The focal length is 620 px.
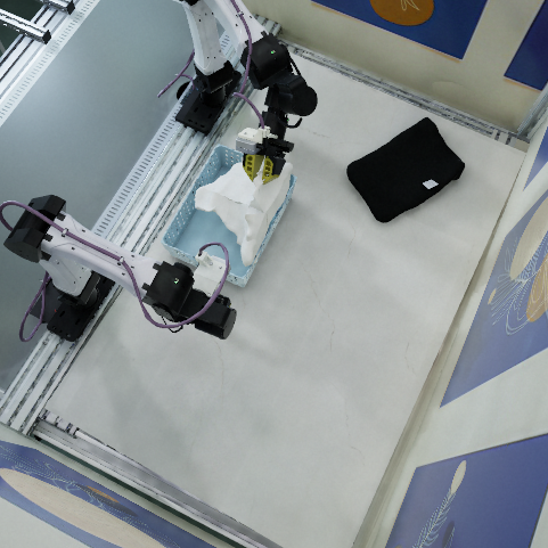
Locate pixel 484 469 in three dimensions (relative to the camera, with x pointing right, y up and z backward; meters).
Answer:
(0.268, -0.249, -0.781)

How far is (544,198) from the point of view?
3.777 feet

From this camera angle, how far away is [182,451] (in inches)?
51.31

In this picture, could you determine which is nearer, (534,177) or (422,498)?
(422,498)

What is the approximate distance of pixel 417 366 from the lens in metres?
1.38

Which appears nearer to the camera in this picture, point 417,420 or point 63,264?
point 63,264

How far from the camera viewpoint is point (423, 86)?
167.0 cm

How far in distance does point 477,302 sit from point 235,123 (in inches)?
29.79

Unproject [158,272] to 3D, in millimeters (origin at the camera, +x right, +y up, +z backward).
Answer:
(-188, 2, -1009)

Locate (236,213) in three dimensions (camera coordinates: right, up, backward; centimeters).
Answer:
(-8.4, 13.5, -137.1)

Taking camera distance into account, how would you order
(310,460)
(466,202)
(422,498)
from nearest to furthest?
1. (422,498)
2. (310,460)
3. (466,202)

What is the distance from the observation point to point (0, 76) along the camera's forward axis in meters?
1.64

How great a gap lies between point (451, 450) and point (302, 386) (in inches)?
17.25

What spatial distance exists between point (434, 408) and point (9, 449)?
0.80 meters

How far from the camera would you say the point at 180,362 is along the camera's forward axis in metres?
1.37

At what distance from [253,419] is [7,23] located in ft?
4.07

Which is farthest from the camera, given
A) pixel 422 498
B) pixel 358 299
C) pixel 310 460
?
pixel 358 299

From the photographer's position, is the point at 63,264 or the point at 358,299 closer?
the point at 63,264

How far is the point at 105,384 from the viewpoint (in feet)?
4.43

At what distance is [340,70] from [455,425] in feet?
3.42

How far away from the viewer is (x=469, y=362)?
44.74 inches

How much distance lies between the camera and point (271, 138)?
1223mm

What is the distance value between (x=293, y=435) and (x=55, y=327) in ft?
1.92
